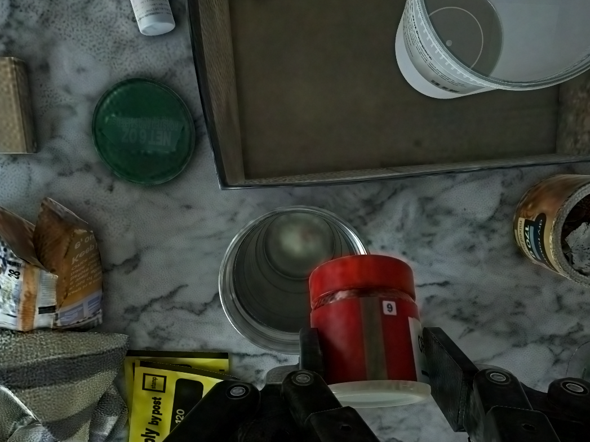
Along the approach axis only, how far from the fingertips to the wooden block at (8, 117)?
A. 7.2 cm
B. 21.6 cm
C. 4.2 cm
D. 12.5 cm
B
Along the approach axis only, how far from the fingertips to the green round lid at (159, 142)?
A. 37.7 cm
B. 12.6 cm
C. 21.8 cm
C
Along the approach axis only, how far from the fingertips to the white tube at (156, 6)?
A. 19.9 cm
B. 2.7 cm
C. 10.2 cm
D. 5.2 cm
A
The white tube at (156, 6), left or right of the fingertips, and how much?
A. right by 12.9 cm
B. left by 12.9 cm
B
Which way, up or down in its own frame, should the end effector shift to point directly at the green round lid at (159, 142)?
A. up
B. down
A
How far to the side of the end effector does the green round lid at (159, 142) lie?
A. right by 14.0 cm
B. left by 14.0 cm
B
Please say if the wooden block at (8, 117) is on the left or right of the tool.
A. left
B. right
A
